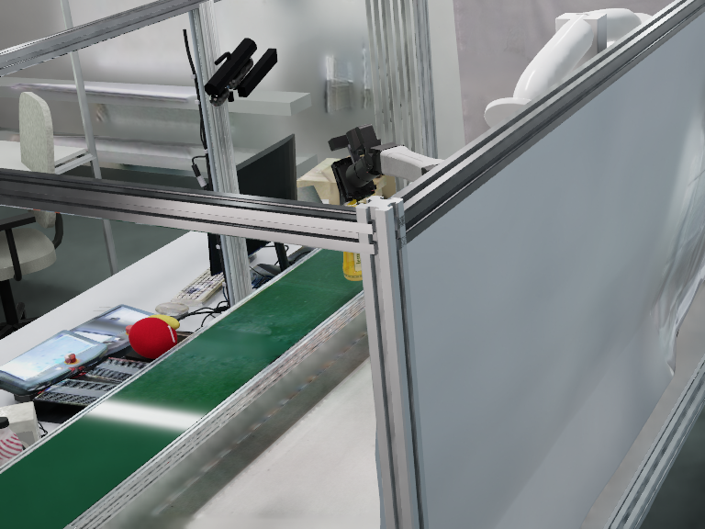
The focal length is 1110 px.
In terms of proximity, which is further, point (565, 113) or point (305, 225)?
point (565, 113)

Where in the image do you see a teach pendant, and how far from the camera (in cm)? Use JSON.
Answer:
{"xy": [48, 354], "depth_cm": 313.9}

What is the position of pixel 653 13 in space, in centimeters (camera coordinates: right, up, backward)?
(92.9, 77.6, -343.8)

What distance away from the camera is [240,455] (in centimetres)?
258.2

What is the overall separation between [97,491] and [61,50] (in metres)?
0.91

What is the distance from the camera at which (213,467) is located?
2546 millimetres

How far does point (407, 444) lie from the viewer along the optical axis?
1297 millimetres

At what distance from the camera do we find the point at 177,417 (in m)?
2.37

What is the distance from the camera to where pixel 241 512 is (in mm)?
2376

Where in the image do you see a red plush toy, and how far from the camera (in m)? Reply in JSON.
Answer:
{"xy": [157, 342], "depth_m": 3.090}

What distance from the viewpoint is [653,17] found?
80.89 inches

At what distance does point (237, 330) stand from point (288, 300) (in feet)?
0.63

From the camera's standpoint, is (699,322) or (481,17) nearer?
(699,322)

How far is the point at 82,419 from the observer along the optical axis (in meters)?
2.40

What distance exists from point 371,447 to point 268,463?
0.24m

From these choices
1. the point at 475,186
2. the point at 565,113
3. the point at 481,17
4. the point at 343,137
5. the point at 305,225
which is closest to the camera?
the point at 305,225

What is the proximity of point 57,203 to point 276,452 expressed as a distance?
4.158 ft

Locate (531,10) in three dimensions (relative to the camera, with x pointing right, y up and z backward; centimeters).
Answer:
(58.9, 83.3, -365.1)

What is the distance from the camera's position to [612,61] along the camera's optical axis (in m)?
1.78
